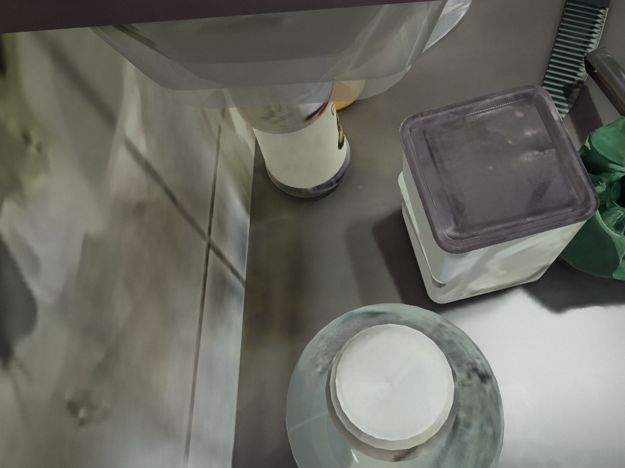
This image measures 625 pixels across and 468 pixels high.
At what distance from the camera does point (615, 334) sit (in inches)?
18.06

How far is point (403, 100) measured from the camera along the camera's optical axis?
1.856 ft

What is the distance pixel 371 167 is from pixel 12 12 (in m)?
0.44

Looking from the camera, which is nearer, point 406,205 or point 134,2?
point 134,2

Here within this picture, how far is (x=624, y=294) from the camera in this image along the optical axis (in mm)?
469

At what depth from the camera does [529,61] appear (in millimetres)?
563

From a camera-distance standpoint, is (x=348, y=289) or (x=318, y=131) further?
(x=348, y=289)

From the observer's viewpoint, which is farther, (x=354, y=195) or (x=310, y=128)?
(x=354, y=195)

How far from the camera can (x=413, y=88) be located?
569 mm

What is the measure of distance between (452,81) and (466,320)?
24.0cm

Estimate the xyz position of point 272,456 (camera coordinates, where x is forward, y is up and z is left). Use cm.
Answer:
(45.9, -17.9, 3.2)

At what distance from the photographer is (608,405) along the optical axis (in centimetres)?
44.0

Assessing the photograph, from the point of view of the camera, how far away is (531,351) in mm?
462

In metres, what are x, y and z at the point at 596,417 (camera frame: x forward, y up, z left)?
(0.438, -0.141, -0.217)

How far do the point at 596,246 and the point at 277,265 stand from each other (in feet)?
0.85

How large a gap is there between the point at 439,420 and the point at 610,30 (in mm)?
549

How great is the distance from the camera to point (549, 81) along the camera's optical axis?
54.6cm

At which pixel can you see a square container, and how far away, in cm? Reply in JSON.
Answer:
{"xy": [536, 175], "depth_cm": 37.6}
